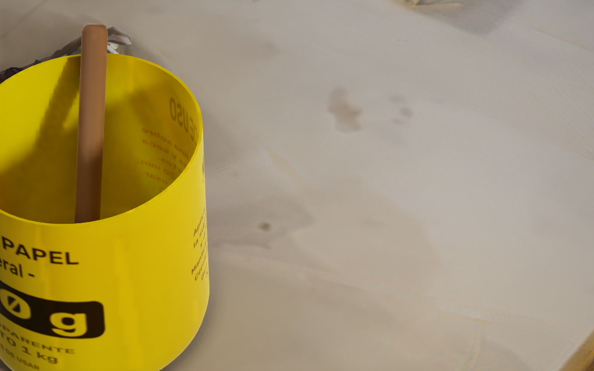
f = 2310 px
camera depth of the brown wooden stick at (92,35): 0.98 meters
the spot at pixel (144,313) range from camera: 0.98 meters
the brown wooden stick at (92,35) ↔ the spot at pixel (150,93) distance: 0.04 meters
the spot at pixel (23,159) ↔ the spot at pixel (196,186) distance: 0.10 meters
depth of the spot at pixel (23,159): 1.02 meters
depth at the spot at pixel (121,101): 1.01 meters
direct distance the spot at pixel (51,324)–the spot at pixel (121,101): 0.11 meters
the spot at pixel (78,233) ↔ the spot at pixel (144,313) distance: 0.06 meters
